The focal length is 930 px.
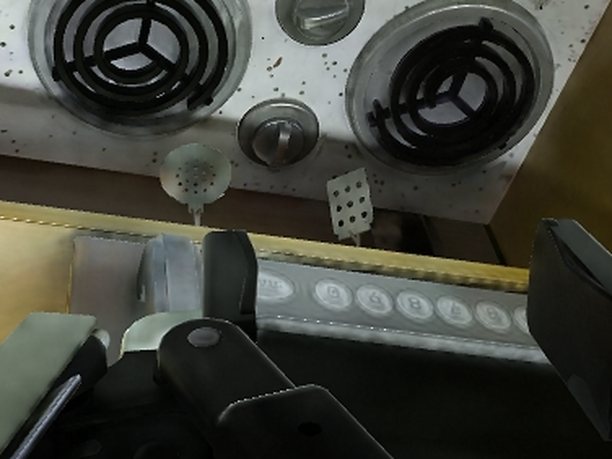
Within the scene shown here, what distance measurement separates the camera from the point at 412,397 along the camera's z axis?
0.335 m

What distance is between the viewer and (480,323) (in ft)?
1.199

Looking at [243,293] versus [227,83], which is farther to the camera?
[227,83]

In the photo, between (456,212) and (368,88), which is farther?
(456,212)

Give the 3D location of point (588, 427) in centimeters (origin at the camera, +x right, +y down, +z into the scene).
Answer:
(10.3, 7.2, 35.2)

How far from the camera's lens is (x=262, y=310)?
33.4 centimetres

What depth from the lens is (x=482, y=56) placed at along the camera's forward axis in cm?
58.5

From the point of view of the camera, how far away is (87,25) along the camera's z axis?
1.745ft

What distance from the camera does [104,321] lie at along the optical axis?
30.7cm

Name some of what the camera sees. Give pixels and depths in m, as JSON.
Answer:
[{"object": "hob knob", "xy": [271, 135], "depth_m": 0.609}, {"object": "hanging perforated utensil", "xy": [340, 215], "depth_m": 0.567}, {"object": "hanging perforated disc", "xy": [218, 183], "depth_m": 0.543}]

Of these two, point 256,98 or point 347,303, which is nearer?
point 347,303

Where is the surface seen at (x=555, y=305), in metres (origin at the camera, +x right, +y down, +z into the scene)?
(0.042, 0.013, 0.159)

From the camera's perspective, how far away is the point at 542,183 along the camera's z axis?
0.641m

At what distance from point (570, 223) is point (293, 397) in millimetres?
81

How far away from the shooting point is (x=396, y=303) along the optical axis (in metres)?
0.359

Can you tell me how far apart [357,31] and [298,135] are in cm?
7.8

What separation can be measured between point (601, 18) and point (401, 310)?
0.329 m

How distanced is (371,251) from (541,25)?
287mm
